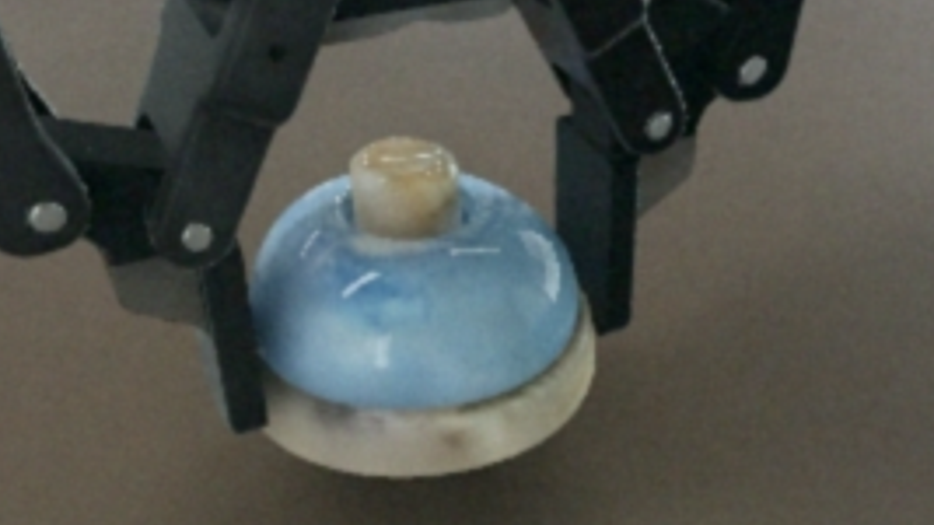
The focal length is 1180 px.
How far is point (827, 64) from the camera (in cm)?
38.0
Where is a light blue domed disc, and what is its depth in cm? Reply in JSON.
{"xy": [376, 341], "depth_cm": 18.9}
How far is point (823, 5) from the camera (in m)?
0.419
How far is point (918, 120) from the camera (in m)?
0.350
